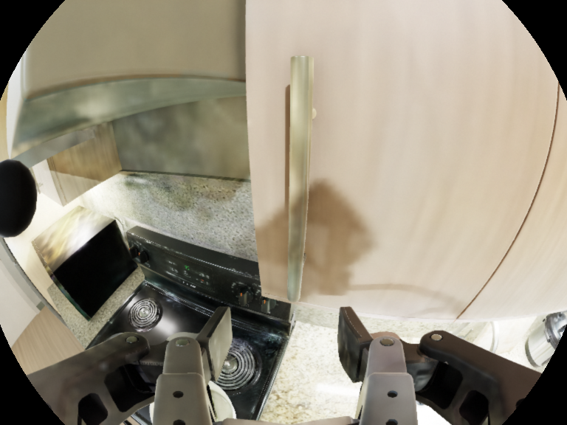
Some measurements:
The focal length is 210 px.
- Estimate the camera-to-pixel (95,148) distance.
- That's 53.8cm.
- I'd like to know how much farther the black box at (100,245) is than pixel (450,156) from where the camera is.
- By about 62.0cm.
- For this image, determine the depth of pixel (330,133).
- It's roughly 12.8cm from the lens.
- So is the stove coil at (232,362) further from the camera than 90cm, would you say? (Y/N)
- N
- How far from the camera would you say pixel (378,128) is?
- 11.6cm or so.
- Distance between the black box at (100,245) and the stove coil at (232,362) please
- Roughly 80.4cm.
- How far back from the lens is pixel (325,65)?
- 10.5cm or so.
